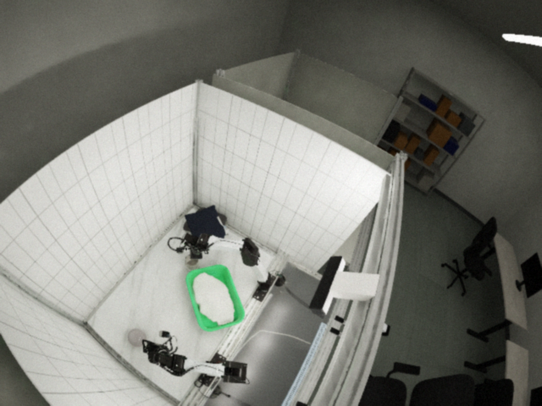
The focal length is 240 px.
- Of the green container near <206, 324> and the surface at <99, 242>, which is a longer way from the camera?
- The green container near <206, 324> lies farther out.
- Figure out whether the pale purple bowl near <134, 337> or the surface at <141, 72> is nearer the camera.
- It's the pale purple bowl near <134, 337>.
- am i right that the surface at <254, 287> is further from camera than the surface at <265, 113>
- yes
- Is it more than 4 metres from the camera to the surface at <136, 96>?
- no
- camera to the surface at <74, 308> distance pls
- Maybe 0.905 metres.
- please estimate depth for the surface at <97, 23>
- Roughly 1.080 metres.
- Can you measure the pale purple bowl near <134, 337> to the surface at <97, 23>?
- About 2.125 metres.
